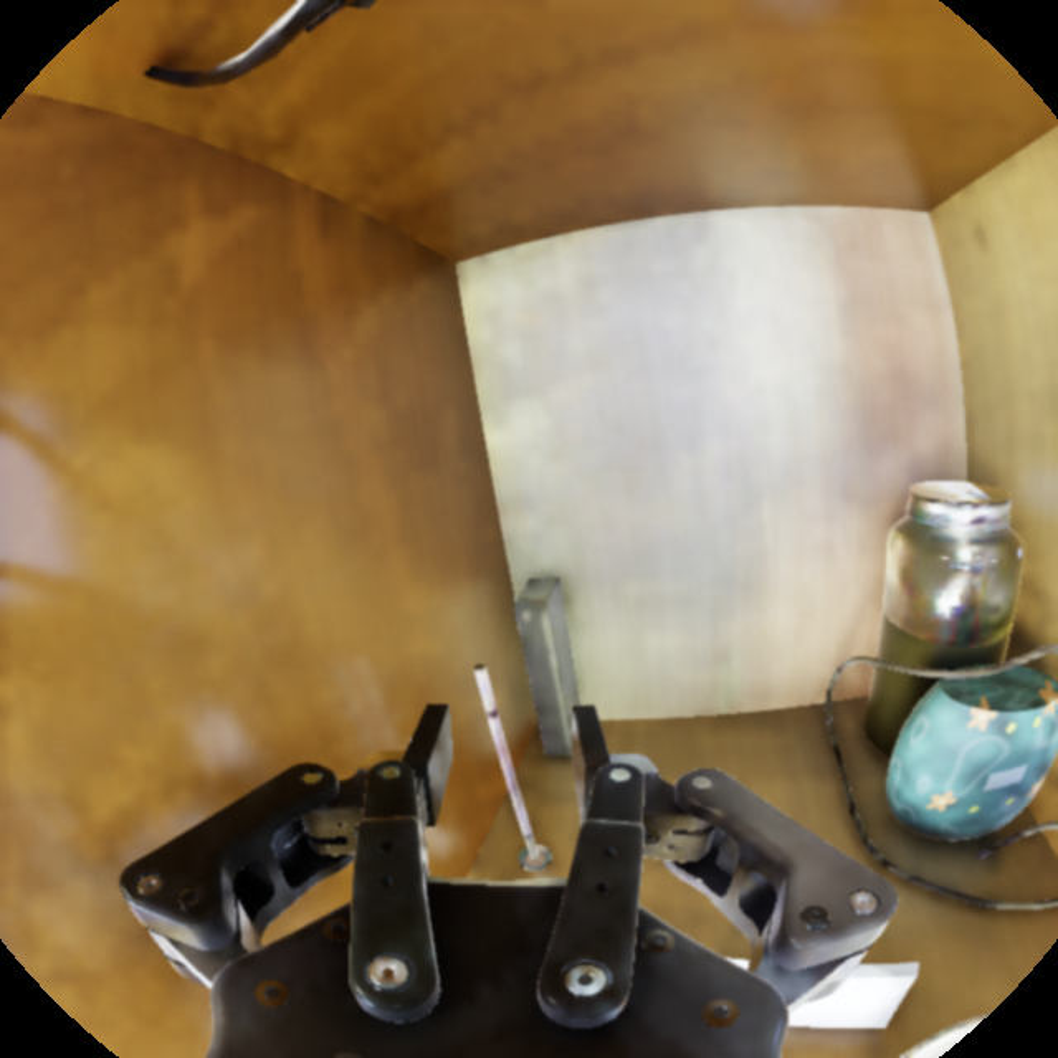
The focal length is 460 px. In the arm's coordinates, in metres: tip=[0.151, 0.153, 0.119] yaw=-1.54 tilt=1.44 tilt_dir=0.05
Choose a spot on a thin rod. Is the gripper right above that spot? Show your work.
Thin rod: at (538, 855)
Going straight down, the gripper lands at: (563, 921)
Error right in the image ≈ -0.011 m
Error up in the image ≈ 0.044 m
Image right, in the arm's axes = (cos(yaw), sin(yaw)) = (cos(-1.54), sin(-1.54)) = (0.031, -1.000)
Image up, in the arm's axes = (-sin(yaw), cos(yaw)) = (1.000, 0.031)
Move = error right × image right + error up × image up = -0.011 × (0.031, -1.000) + 0.044 × (1.000, 0.031) = (0.044, 0.012) m
Goal = tip + move = (0.151, 0.153) + (0.044, 0.012) = (0.195, 0.165) m
Distance to move = √(0.044² + 0.012²) = 0.046 m
Lined up (within 0.02 m)? 0.046 ≥ 0.02, so no
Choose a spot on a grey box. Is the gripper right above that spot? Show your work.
Grey box: at (549, 681)
Going straight down, the gripper lands at: (563, 921)
Error right in the image ≈ 0.009 m (measured parallel to the ground, though from here the point appears left of the landing spot)
Error up in the image ≈ 0.135 m
Image right, in the arm's axes = (cos(yaw), sin(yaw)) = (cos(-1.54), sin(-1.54)) = (0.031, -1.000)
Image up, in the arm's axes = (-sin(yaw), cos(yaw)) = (1.000, 0.031)
Move = error right × image right + error up × image up = 0.009 × (0.031, -1.000) + 0.135 × (1.000, 0.031) = (0.135, -0.005) m
Goal = tip + move = (0.151, 0.153) + (0.135, -0.005) = (0.286, 0.148) m
Distance to move = √(0.135² + (-0.005)²) = 0.135 m
Lined up (within 0.02 m)? 0.135 ≥ 0.02, so no
